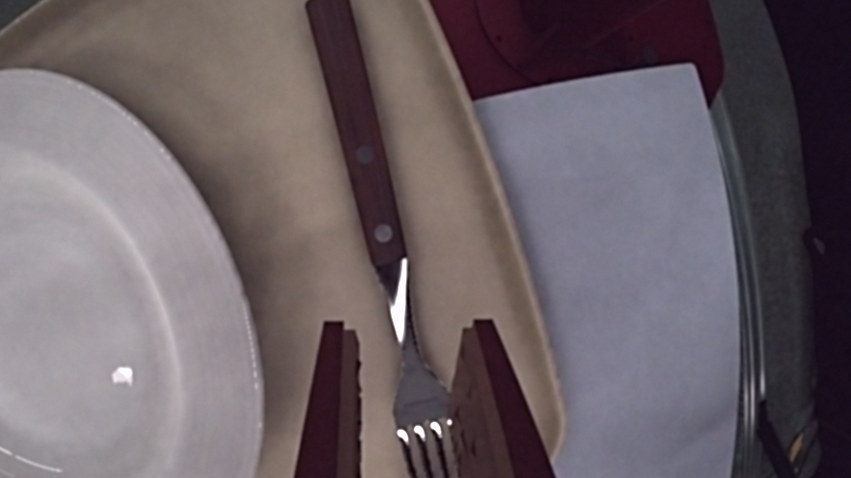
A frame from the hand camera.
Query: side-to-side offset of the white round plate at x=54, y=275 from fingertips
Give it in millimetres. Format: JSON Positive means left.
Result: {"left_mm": 130}
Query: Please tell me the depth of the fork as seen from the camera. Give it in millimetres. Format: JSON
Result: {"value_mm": 151}
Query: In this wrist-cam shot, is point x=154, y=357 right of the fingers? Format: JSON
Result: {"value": false}
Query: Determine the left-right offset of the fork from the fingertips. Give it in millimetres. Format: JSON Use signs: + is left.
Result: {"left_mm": 7}
